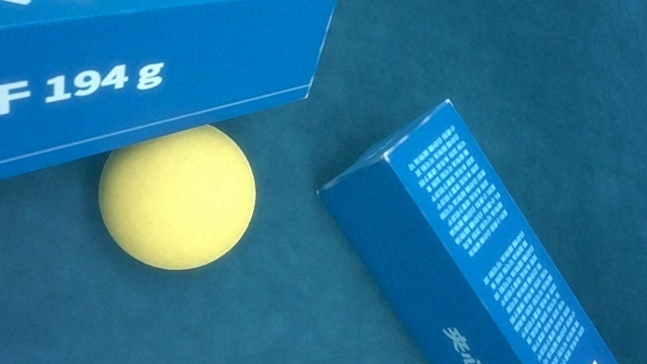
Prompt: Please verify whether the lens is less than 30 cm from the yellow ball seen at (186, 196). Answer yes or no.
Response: Yes

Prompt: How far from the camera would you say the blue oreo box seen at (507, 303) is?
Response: 24.4 cm

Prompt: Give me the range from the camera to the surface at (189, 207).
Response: 19.7 cm

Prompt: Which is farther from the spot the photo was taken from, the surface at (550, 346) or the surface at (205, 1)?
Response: The surface at (550, 346)

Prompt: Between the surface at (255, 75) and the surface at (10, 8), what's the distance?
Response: 7.7 cm

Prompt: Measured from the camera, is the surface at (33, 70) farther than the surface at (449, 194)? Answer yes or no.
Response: No

